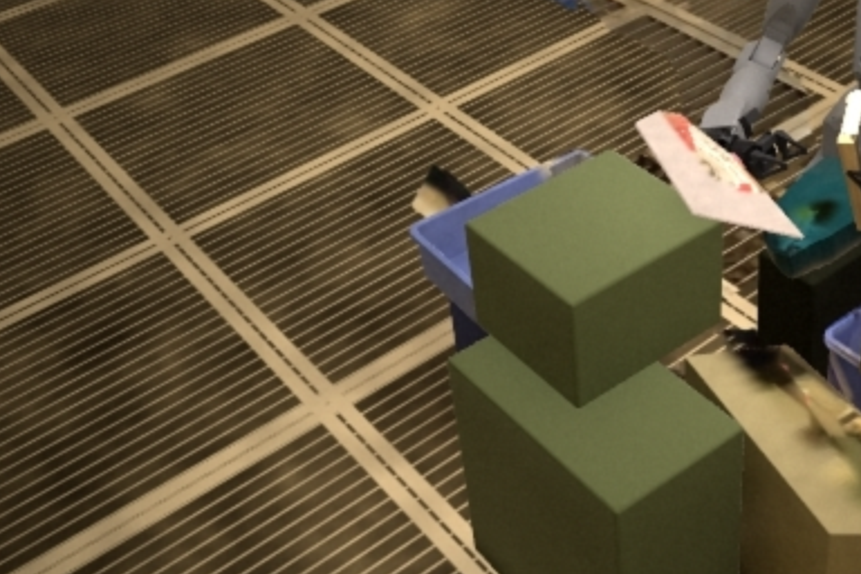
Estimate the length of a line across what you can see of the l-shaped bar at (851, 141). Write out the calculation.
Actual span ≈ 16.0 cm
Edges: (850, 170), (853, 92)
Apparent span = √((853 - 850)² + (170 - 92)²) = 78 px
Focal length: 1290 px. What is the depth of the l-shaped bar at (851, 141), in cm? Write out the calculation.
Distance from the camera = focal length × actual span / apparent span = 1290 × 16.0 / 78 = 264.6 cm
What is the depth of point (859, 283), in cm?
294.0
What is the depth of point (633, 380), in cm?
236.5
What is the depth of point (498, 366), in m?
2.423
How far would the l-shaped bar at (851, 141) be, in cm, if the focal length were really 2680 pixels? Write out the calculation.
Distance from the camera = focal length × actual span / apparent span = 2680 × 16.0 / 78 = 549.7 cm
